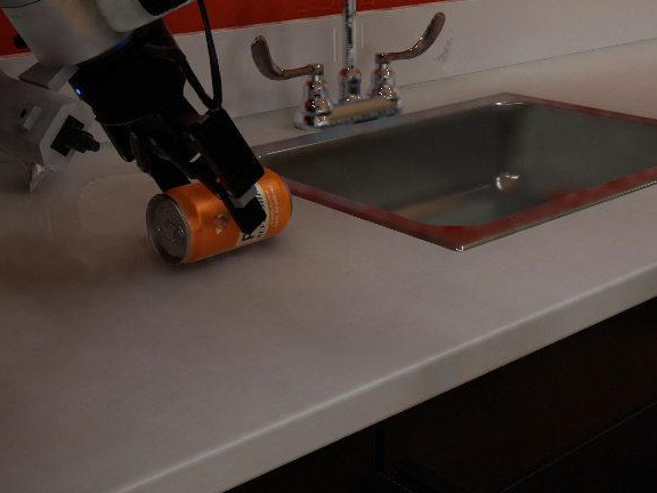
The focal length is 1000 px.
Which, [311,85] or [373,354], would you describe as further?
[311,85]

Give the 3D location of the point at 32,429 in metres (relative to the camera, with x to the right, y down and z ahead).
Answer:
(-0.153, 0.095, 0.518)

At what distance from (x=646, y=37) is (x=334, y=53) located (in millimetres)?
702

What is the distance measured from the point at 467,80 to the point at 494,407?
0.80 meters

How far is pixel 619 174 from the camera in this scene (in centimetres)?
116.6

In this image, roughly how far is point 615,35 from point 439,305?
1136mm

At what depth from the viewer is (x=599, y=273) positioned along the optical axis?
70.8cm

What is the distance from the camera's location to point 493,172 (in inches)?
50.08

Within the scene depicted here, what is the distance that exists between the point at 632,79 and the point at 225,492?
1036mm

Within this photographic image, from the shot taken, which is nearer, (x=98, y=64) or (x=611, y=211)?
(x=98, y=64)

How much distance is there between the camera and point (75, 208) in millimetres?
872

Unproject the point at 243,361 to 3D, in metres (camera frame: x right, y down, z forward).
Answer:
(-0.050, 0.067, 0.588)

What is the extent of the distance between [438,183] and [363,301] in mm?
566

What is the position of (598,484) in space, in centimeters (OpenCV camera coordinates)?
(14.9, 13.1, 55.0)

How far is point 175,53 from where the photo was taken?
1.959ft

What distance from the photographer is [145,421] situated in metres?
0.52

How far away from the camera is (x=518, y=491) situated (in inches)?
21.45

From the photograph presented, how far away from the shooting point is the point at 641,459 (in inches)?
22.54

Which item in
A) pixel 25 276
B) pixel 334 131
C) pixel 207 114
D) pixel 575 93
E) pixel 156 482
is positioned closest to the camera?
pixel 156 482

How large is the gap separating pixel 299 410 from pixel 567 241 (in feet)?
1.06

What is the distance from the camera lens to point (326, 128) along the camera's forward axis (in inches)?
44.39

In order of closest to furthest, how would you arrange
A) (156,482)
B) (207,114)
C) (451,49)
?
(156,482)
(207,114)
(451,49)

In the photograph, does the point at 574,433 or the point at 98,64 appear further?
the point at 574,433
